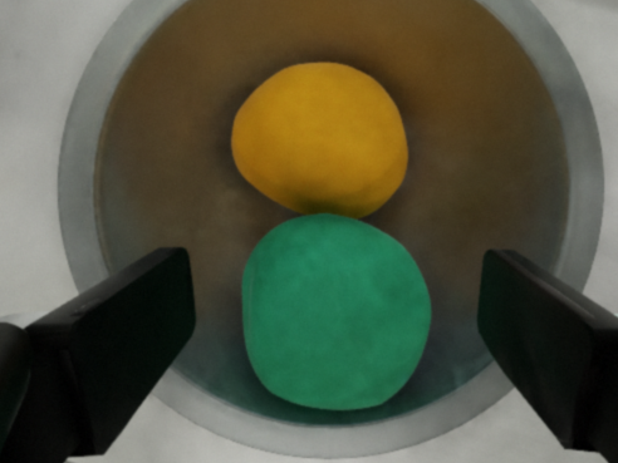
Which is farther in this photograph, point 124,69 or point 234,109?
point 234,109

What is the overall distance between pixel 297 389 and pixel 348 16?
0.126m

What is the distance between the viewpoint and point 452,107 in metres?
0.136

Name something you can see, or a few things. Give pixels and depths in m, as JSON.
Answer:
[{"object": "yellow-orange toy", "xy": [333, 129], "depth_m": 0.107}, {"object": "green toy", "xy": [337, 320], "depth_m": 0.094}]

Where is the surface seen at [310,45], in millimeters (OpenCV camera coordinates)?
(1, -72, 139)

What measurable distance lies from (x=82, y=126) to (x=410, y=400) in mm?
132

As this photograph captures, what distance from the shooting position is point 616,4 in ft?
0.334

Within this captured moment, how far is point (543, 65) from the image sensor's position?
10.2 centimetres

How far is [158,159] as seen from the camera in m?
0.136

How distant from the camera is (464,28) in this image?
114mm

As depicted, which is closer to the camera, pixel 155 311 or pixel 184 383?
pixel 155 311

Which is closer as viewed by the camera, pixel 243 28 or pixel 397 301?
pixel 397 301

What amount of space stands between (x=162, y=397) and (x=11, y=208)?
0.244 feet

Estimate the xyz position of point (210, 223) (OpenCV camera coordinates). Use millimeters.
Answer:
(-41, -3, 153)

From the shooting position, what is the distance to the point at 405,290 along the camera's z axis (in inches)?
3.88

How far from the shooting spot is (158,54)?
118 mm

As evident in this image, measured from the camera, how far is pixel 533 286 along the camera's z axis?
59mm

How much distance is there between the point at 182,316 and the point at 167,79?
8.6 centimetres
